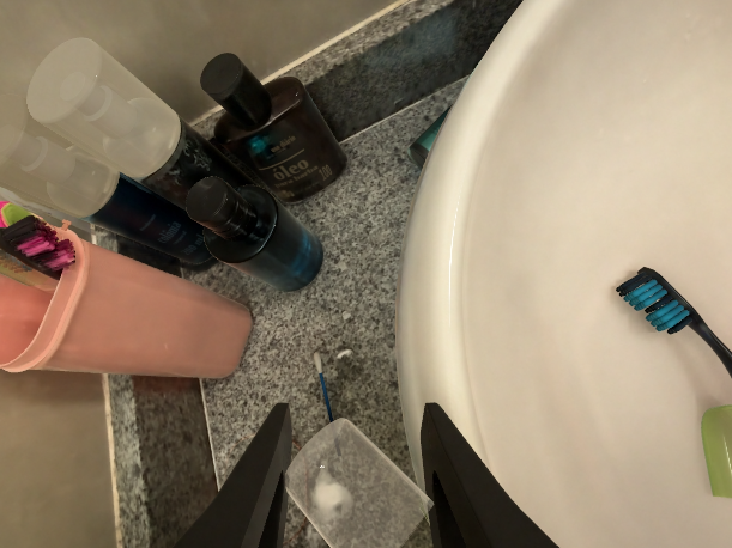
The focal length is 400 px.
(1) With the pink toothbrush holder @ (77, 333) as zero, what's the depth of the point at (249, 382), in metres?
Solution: 0.117 m
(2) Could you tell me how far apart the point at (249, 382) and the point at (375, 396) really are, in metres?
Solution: 0.096 m
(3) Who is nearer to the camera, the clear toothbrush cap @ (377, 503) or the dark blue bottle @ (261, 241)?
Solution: The clear toothbrush cap
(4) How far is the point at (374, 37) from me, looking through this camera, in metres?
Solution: 0.253 m
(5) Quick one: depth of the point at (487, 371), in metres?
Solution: 0.142 m
